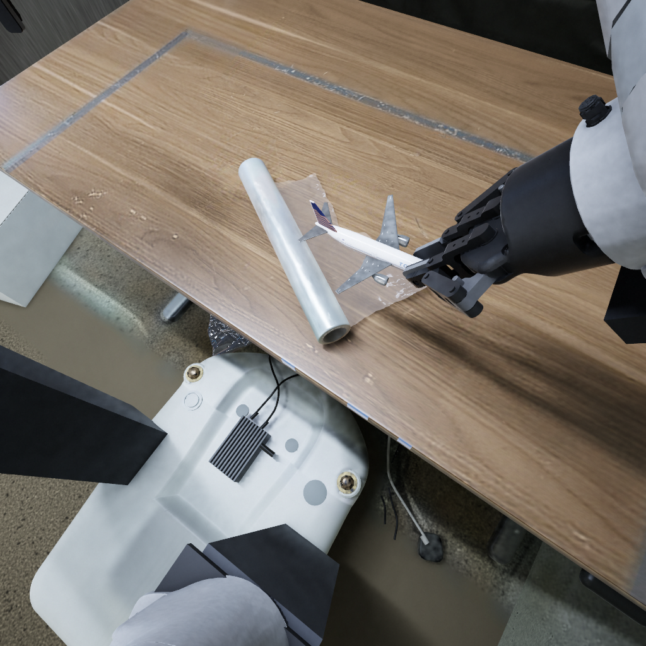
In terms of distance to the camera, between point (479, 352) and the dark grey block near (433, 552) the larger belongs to the dark grey block near (433, 552).
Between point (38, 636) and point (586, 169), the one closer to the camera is point (586, 169).
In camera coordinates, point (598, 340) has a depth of 0.463 metres.
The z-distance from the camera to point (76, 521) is 0.886 metres.
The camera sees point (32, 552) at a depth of 1.183 metres.
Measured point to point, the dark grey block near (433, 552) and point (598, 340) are 0.876 metres apart.
